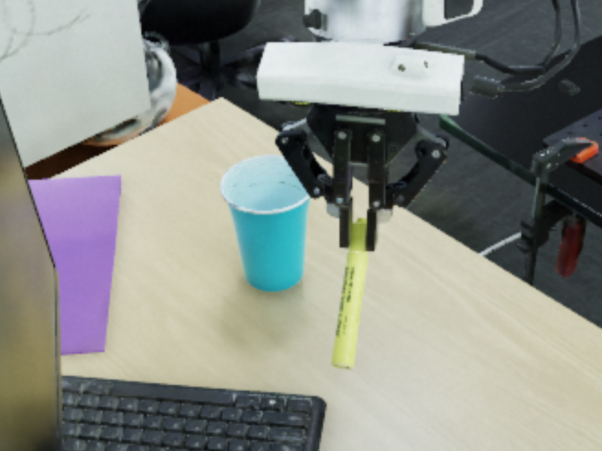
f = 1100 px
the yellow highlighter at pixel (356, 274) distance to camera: 0.87 m
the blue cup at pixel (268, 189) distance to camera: 1.14 m
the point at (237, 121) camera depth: 1.39 m
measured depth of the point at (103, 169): 1.32 m
